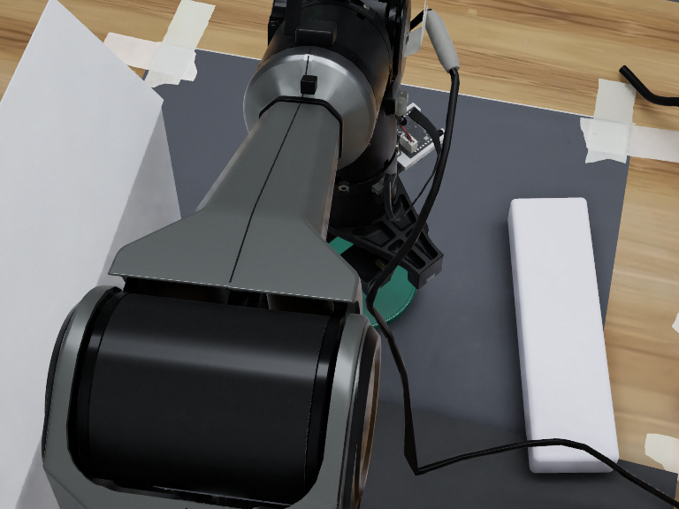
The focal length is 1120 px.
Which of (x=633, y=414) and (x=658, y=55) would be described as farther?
(x=658, y=55)

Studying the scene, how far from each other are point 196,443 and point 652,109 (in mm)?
649

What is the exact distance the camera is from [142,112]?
2.110 feet

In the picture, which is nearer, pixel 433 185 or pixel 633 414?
pixel 433 185

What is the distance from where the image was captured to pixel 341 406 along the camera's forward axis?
32.2 centimetres

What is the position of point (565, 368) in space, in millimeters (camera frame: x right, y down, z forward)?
(150, 76, 743)

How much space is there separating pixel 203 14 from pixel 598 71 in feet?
1.091

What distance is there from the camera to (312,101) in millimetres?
450

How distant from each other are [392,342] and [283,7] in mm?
192

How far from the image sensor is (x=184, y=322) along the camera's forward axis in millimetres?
340

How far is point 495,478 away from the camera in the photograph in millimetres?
732

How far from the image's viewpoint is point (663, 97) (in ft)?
2.817

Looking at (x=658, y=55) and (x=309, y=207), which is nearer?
(x=309, y=207)

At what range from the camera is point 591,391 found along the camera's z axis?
2.410 feet

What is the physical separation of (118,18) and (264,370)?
2.250 feet

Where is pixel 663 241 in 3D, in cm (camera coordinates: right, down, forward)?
(23.9, -0.9, 82.4)

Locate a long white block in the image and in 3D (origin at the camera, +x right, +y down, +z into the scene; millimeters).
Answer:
(566,286), at (157, 22, 773)

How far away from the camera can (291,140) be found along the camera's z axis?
1.386 feet
